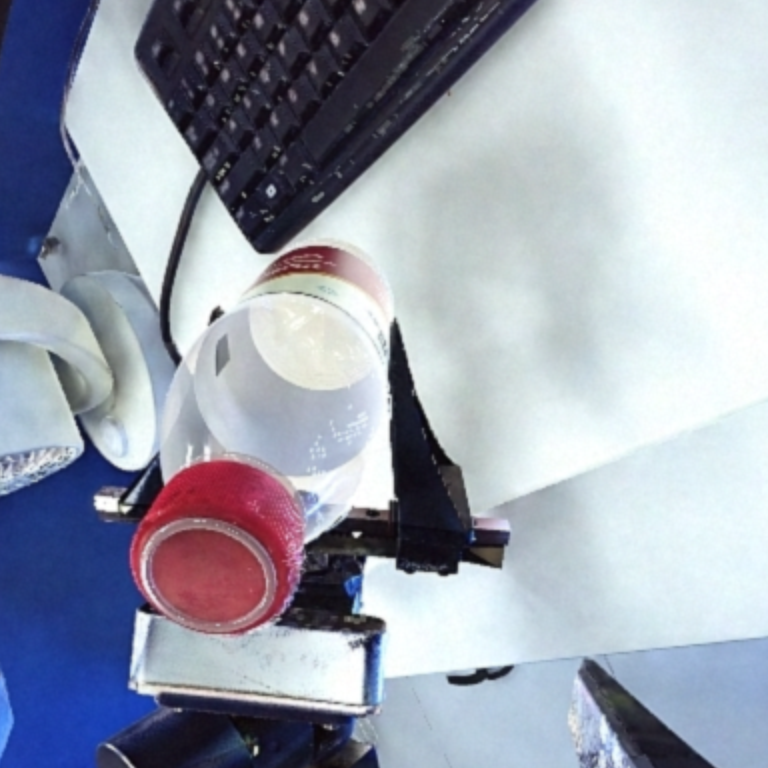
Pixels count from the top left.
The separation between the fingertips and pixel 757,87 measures 26.8 centimetres.
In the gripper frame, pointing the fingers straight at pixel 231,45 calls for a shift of 5.1 centimetres to the left and 11.9 centimetres up.
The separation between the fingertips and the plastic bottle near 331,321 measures 10.7 centimetres.
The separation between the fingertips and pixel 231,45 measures 36.8 centimetres.
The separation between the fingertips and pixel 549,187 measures 27.1 centimetres.
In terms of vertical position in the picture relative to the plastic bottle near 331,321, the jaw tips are further down.
